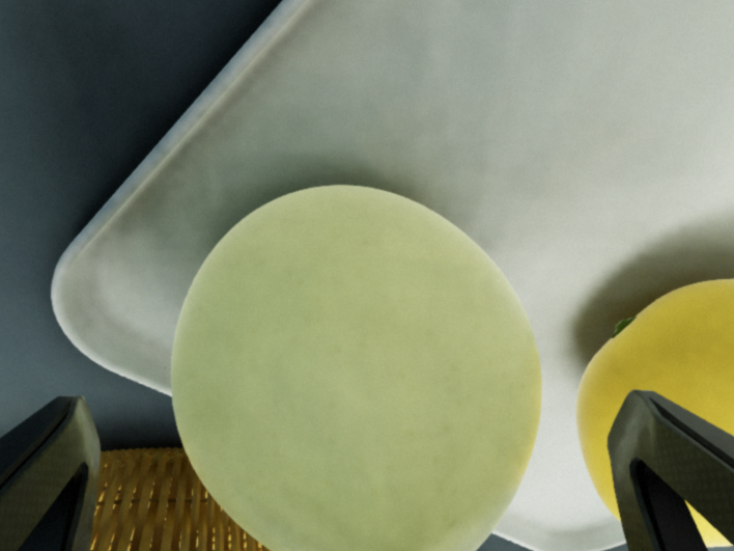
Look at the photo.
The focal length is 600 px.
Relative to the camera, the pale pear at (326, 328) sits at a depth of 9 centimeters.
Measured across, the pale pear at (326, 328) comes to 7 centimeters.
